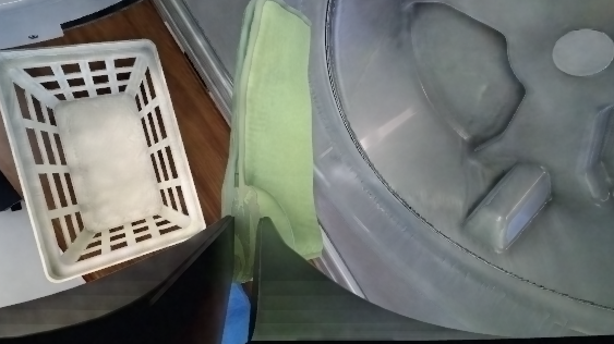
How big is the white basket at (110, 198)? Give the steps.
Actual span ≈ 15.1 cm
Opposite edges: (69, 44), (128, 259)
Apparent span = sqrt((128 - 69)^2 + (259 - 44)^2) = 223 px
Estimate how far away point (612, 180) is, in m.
0.22
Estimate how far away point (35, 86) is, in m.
0.24
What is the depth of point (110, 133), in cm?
28.4
